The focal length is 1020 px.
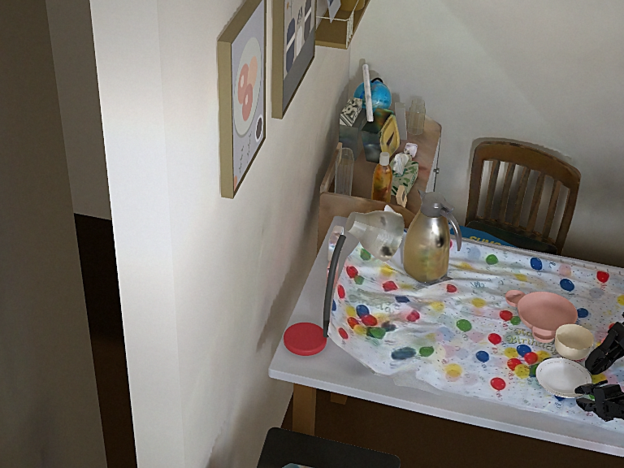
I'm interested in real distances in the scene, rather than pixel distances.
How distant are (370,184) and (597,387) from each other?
117.9cm

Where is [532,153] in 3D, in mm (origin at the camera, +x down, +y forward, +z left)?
(-291, 3693, -802)

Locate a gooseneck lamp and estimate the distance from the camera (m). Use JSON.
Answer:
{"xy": [375, 231], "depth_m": 2.716}

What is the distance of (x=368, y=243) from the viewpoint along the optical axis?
2.732m

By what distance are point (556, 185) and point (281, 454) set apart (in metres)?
1.475

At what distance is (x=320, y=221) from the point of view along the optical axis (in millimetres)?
3419

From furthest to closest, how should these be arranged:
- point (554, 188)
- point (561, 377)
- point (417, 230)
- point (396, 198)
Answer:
point (554, 188) → point (396, 198) → point (417, 230) → point (561, 377)

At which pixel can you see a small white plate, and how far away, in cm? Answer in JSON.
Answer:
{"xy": [547, 375], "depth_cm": 280.4}

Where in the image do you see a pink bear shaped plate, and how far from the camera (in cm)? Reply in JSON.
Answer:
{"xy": [542, 304], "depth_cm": 304.7}

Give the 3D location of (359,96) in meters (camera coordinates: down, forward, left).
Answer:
(-0.496, 3.659, -0.171)

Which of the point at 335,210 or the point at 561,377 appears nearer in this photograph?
the point at 561,377

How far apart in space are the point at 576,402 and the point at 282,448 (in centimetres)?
85.2

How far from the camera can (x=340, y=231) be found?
3169 millimetres

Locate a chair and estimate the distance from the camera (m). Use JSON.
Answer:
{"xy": [493, 225], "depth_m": 3.916}

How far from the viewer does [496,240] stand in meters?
3.806

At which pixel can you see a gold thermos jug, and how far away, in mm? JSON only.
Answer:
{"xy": [435, 247], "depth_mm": 3025}

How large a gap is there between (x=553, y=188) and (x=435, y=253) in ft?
2.859

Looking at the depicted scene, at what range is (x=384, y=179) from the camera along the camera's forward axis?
3.317m

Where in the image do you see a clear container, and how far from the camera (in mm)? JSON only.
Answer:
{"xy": [346, 168], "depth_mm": 3316}

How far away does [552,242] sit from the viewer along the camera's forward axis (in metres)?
3.816

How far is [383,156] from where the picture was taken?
3285mm

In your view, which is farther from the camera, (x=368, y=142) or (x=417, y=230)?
(x=368, y=142)

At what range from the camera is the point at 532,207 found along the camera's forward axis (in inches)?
149.52
